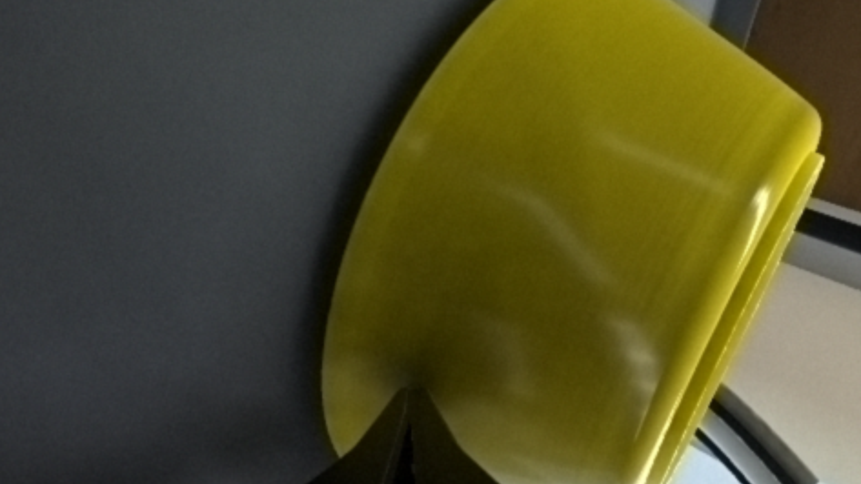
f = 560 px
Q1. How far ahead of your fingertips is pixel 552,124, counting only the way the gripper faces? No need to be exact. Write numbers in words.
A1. Three centimetres.

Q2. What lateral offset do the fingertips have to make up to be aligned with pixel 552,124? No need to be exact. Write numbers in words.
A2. Right: three centimetres.

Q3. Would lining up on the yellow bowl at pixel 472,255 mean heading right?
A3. Yes.

